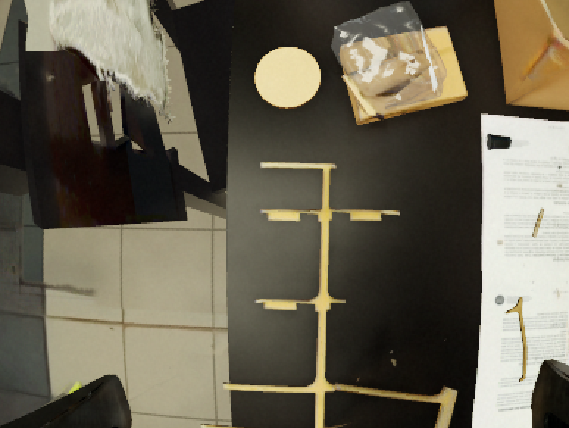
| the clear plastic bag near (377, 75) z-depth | 317 millimeters. |
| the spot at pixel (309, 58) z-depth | 381 millimeters. |
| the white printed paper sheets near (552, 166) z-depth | 365 millimeters. |
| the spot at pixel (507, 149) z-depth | 369 millimeters. |
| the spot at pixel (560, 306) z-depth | 357 millimeters. |
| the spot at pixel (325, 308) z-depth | 368 millimeters. |
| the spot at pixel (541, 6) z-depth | 261 millimeters. |
